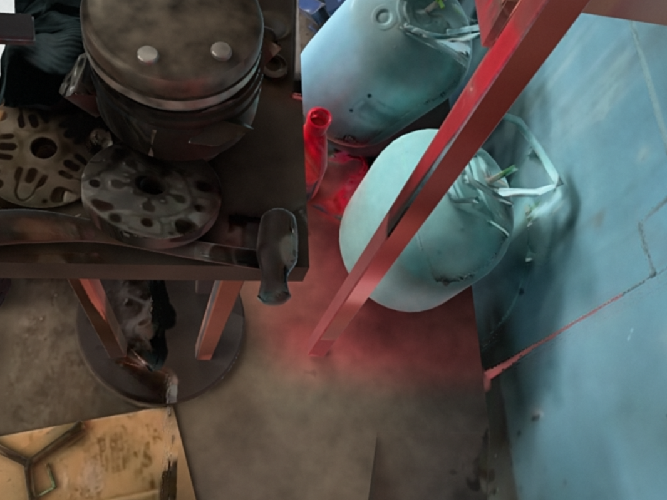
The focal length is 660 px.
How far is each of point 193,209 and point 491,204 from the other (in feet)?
1.839

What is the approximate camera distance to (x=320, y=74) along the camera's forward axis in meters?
1.162

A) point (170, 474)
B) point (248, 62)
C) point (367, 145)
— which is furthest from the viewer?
point (367, 145)

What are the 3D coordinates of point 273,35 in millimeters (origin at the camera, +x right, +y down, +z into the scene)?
(-47, -167, 515)

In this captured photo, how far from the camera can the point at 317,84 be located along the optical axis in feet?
3.863

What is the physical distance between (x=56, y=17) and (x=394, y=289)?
649mm

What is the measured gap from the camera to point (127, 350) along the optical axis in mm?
1056

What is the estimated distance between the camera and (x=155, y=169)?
51.0cm

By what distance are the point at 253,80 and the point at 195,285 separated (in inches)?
27.67

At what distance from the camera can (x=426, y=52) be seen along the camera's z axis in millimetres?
1050

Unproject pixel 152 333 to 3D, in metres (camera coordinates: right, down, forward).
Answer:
(-0.296, 0.136, 1.077)

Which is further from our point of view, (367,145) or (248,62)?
(367,145)

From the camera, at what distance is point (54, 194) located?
502 mm

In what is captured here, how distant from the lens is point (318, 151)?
112.3cm

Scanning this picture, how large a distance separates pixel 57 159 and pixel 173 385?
60.8 centimetres

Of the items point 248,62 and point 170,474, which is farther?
point 170,474

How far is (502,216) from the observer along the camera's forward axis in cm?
95.7
